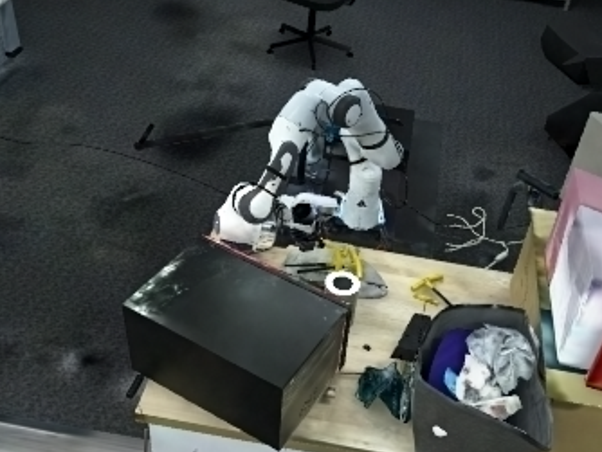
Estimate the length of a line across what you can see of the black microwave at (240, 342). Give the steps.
Real size: about 58.9 cm
Edge pixels: (122, 303), (336, 374)
Size in the image = sqrt((336 - 122)^2 + (374 - 303)^2) = 225 px
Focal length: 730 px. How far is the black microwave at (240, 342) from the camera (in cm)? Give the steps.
Depth = focal length * real size / size in the image = 730 * 58.9 / 225 = 191.1 cm
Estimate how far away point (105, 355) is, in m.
3.139
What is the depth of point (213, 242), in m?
2.012
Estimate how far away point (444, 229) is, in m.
4.054
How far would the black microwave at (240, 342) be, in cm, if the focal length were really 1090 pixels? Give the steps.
Depth = focal length * real size / size in the image = 1090 * 58.9 / 225 = 285.3 cm
